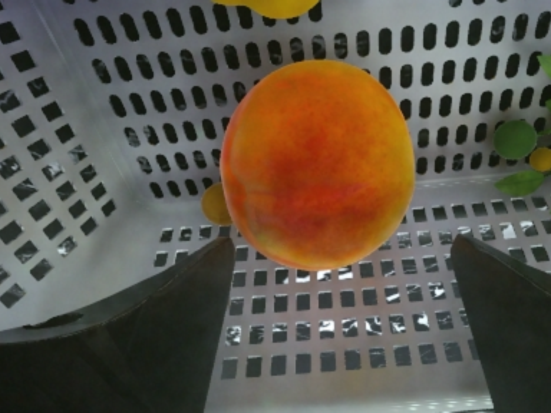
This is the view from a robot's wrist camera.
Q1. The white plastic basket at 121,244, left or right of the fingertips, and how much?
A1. 11.2 cm to the left

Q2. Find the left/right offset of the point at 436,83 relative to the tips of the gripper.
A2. 4.4 cm to the right

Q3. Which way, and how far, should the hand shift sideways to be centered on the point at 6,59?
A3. 12.5 cm to the left

